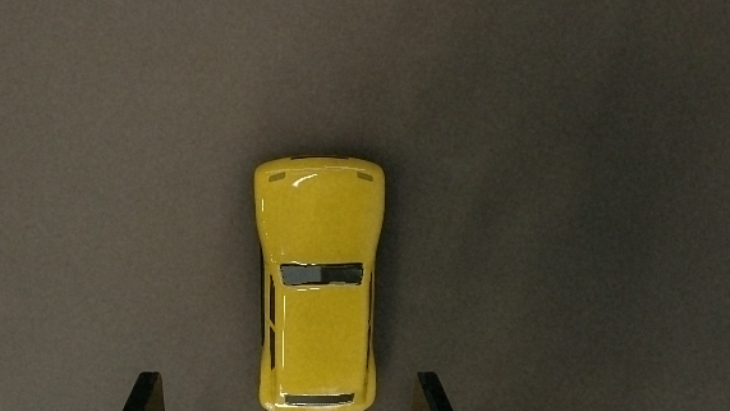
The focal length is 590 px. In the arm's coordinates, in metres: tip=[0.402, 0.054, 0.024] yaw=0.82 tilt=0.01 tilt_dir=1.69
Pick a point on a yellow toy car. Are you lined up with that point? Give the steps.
Yellow toy car: pixel (336, 379)
Where the gripper would land: (287, 355)
Offset right in the picture: about 0.018 m
Offset up in the picture: about -0.011 m
Picture right, in the arm's axes = (cos(yaw), sin(yaw)) = (cos(0.82), sin(0.82)) = (0.682, 0.731)
Picture up, in the arm's axes = (-sin(yaw), cos(yaw)) = (-0.731, 0.682)
Move = offset right * picture right + offset up * picture up = 0.018 * (0.682, 0.731) + (-0.011) * (-0.731, 0.682) = (0.020, 0.006) m
Target = tip + move = (0.402, 0.054) + (0.020, 0.006) = (0.422, 0.060) m
Distance to move = sqrt(0.020^2 + 0.006^2) = 0.021 m
Lined up (within 0.02 m)? 0.021 >= 0.02, so no
